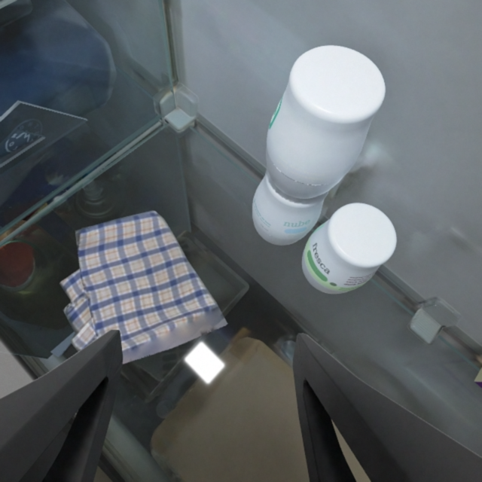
**Question:** Measured side to side, is the white roll-on bottle @ [338, 256] larger than 2 centimeters? Reply YES or NO.
**Answer:** YES

**Question:** I'd like the real length of the white roll-on bottle @ [338, 256], please.
**Answer:** It measures roughly 6.8 centimeters.

**Question:** Which lies at the greater depth: the white roll-on bottle @ [338, 256] or the blue checked cloth @ [159, 312]?
**Answer:** The more distant is the blue checked cloth.

